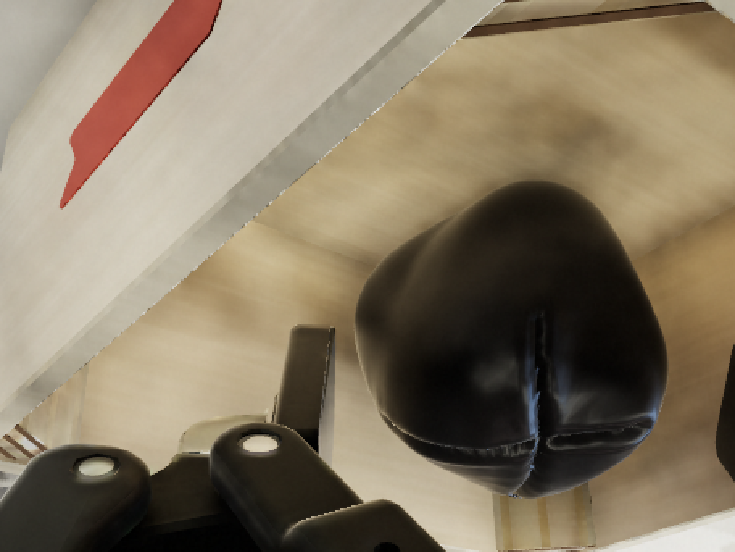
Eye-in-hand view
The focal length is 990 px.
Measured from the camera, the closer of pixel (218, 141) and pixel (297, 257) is pixel (218, 141).
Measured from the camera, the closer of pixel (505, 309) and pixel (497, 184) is pixel (505, 309).
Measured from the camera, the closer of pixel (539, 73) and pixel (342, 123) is pixel (342, 123).
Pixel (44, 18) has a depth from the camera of 6.3 in.
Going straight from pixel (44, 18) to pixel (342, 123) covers 3.8 in.
